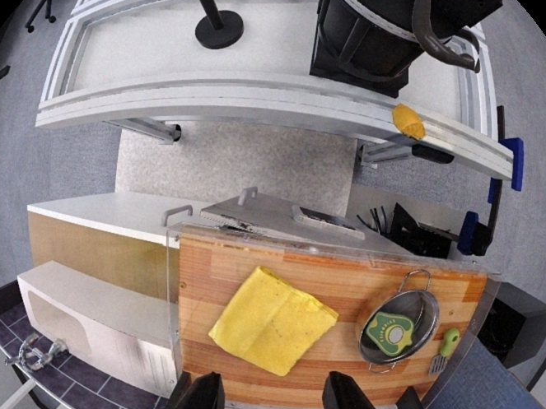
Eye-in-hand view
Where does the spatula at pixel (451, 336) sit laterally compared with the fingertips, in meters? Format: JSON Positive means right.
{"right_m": 0.240}
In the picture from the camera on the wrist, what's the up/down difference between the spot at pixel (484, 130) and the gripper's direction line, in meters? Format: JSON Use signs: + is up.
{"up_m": 0.180}
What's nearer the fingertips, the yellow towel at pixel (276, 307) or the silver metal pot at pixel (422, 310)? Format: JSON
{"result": "yellow towel"}
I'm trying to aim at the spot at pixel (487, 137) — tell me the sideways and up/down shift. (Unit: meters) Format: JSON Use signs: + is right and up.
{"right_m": 0.268, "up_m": 0.172}
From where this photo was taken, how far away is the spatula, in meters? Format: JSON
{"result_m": 0.216}
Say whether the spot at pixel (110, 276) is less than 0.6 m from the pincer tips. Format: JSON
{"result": true}
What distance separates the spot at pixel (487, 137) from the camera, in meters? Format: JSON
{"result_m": 0.180}
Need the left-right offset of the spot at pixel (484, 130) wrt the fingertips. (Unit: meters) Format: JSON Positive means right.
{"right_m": 0.262}
